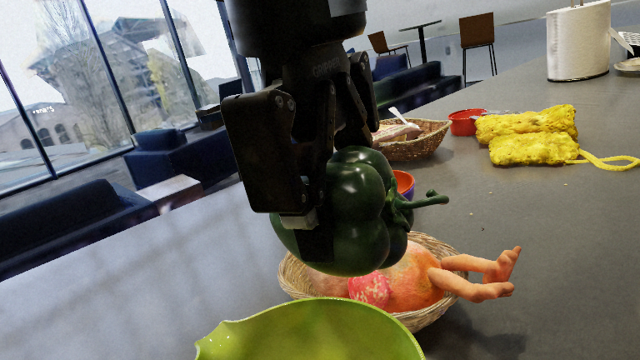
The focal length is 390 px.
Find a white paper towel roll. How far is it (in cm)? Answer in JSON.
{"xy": [587, 37], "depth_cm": 115.6}
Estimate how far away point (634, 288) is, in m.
0.399
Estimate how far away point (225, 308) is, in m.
0.526
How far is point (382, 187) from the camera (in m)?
0.223
